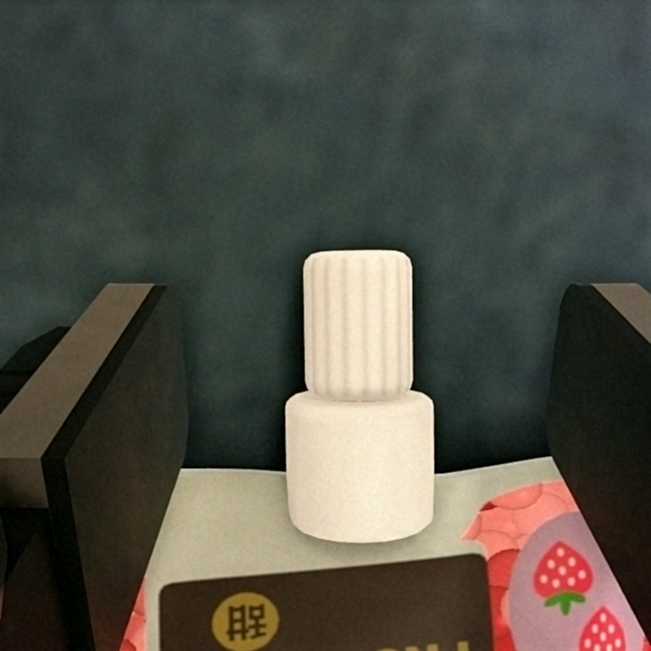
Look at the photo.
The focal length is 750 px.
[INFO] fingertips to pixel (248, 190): Left by 0.016 m, up by 0.014 m and forward by 0.030 m
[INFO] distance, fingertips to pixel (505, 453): 0.034 m
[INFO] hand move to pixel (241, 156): Left by 0.017 m, up by 0.019 m and forward by 0.031 m
